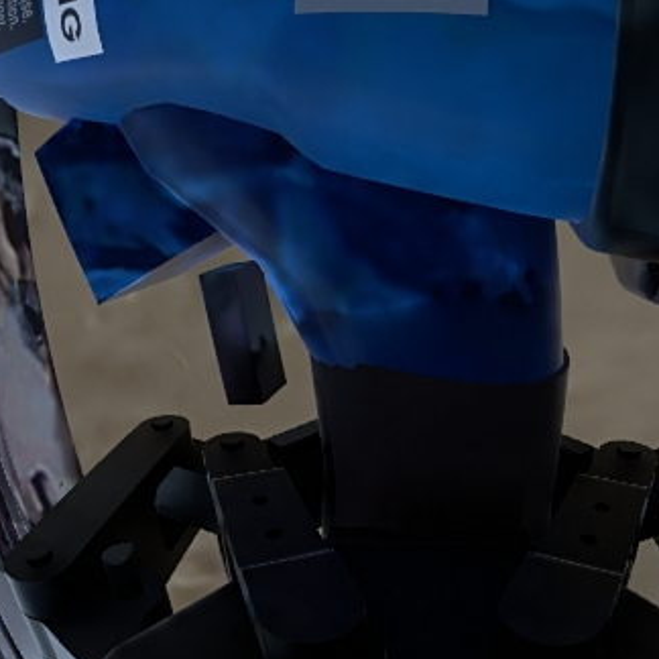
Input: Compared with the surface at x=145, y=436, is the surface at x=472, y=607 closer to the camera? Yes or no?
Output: yes
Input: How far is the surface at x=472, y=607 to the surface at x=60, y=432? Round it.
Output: 0.12 m
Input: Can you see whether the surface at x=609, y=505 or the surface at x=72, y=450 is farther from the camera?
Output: the surface at x=72, y=450
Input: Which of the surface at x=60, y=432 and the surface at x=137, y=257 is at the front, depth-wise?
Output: the surface at x=137, y=257
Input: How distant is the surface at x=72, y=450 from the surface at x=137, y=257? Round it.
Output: 0.08 m
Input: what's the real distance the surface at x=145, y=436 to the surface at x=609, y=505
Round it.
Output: 0.09 m
